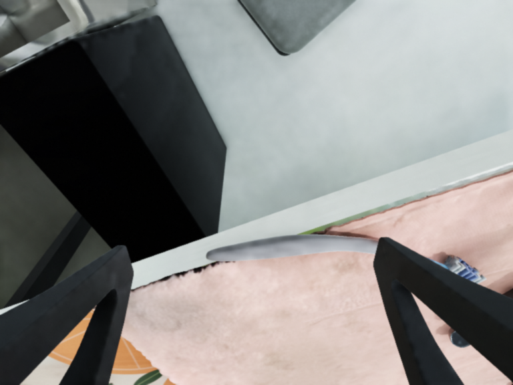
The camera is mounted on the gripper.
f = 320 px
hand lateral shift for pixel (162, 194) - 14 cm left.
the long curved grey utensil @ (284, 249) distance from viewpoint - 20 cm.
hand lateral shift for the long curved grey utensil @ (284, 249) - 2 cm right.
fingertip distance (the black rectangular box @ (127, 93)) - 44 cm.
